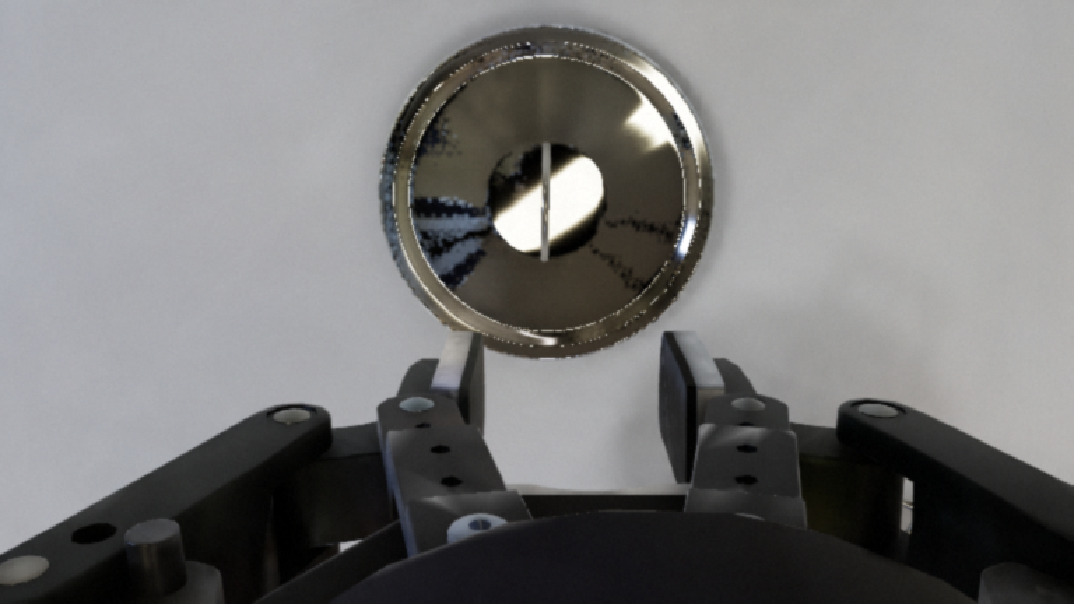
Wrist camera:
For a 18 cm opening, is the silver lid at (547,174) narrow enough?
Yep

